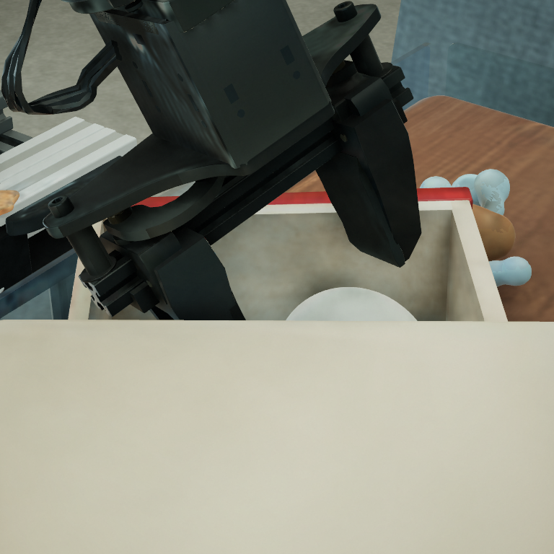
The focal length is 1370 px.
- more distant: point (397, 511) or point (216, 187): Point (216, 187).
- which farther point (337, 411) vs point (503, 263): Point (503, 263).
- range to point (210, 324): 316 millimetres.
- point (211, 462) range from camera: 274 millimetres.
- range point (337, 411) to point (210, 324): 43 millimetres.
